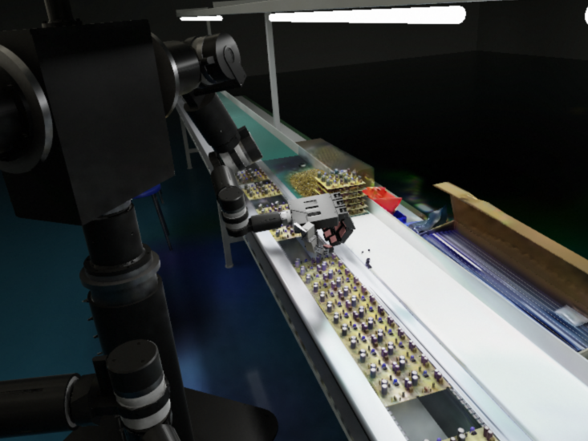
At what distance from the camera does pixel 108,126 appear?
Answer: about 93.0cm
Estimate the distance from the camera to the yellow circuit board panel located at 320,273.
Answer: about 141.9cm
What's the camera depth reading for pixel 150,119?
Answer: about 103.9cm
